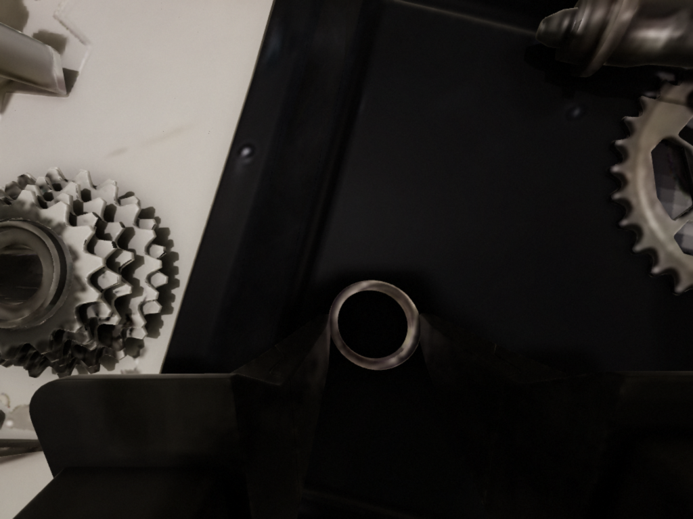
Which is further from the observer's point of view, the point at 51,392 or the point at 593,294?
the point at 593,294

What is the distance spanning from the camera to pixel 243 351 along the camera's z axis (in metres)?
0.108

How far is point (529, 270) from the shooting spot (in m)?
0.123

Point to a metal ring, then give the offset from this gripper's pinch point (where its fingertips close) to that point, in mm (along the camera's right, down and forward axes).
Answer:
(404, 356), offset (13, 11, -5)

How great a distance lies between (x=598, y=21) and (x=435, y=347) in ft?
0.465

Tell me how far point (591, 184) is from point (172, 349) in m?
0.191

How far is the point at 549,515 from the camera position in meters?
0.047

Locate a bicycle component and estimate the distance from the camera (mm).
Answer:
(30, 63), 125 mm

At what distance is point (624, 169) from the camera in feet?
0.406

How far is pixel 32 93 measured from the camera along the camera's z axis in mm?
136

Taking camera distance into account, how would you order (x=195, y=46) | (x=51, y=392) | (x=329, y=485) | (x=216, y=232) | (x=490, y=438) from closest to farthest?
1. (x=51, y=392)
2. (x=490, y=438)
3. (x=216, y=232)
4. (x=329, y=485)
5. (x=195, y=46)

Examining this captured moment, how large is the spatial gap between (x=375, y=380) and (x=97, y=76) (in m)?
0.205

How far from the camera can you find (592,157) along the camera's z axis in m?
0.127

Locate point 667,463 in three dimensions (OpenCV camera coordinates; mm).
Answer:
(40, 25, 33)

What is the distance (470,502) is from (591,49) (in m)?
0.199

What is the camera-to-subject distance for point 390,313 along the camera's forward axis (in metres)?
0.122

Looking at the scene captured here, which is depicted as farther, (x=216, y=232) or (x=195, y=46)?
(x=195, y=46)

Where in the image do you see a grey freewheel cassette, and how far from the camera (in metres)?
(49, 236), 0.099 metres

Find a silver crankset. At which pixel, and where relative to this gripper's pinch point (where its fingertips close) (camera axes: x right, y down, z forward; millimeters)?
[671,112], offset (143, -97, 15)

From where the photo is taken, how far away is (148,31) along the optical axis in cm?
13.8

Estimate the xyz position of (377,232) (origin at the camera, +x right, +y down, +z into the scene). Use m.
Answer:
(0.014, -0.012, 0.124)
